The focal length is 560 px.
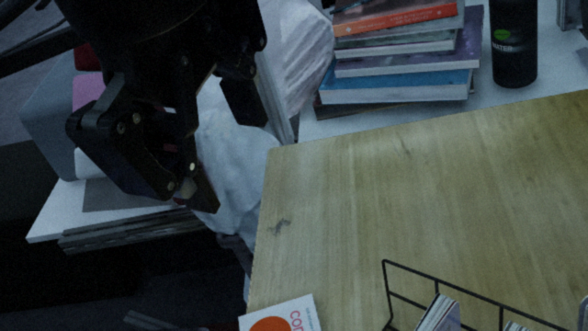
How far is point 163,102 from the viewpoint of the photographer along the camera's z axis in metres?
0.272

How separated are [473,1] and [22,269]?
5.158ft

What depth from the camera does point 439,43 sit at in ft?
3.338

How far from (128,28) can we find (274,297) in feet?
1.839

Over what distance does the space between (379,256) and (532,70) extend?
504mm

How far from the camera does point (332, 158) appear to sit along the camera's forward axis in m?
0.935

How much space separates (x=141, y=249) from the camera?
1.836m

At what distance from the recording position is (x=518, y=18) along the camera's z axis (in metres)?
0.940

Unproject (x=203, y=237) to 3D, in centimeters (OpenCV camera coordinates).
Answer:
(-29.0, 23.1, 178.4)

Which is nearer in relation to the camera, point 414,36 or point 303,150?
point 303,150

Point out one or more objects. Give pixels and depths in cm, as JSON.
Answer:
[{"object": "purple book", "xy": [397, 64], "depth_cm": 103.0}, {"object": "black drinking bottle", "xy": [514, 62], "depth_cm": 99.4}, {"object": "black wire rack", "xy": [388, 325], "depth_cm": 65.9}, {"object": "blue book", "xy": [429, 89], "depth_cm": 99.2}, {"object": "stacked book", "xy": [382, 33], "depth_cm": 105.5}]

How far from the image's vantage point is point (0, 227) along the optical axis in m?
1.682

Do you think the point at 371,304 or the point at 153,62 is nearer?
the point at 153,62

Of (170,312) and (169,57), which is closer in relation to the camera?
(169,57)

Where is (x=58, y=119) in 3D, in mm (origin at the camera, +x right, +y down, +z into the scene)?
(-577, -114, 1364)

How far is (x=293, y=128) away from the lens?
1.313m

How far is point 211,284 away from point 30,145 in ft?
2.712

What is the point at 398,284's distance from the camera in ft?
2.313
